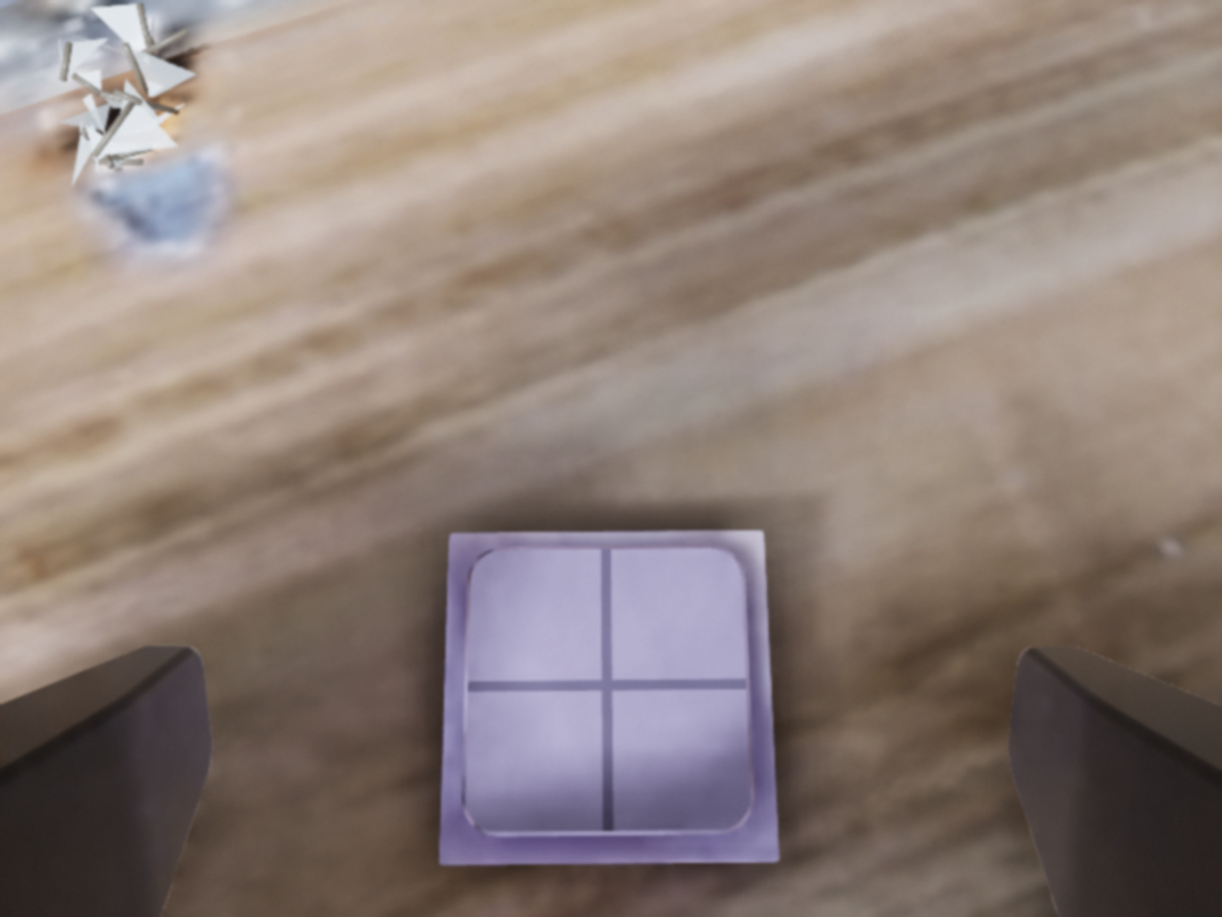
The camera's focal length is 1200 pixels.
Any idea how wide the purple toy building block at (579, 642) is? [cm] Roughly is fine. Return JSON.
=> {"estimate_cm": 3}
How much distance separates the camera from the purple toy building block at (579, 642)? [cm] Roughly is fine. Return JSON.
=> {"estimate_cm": 11}
